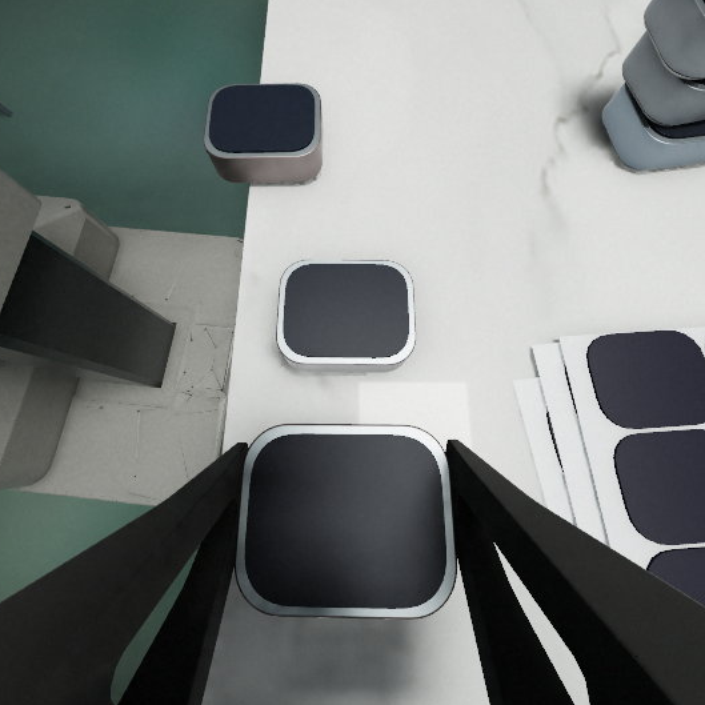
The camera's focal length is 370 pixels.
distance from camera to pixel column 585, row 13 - 22.2 cm.
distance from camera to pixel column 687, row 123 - 17.7 cm.
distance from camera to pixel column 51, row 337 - 39.8 cm.
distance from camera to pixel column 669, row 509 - 15.5 cm.
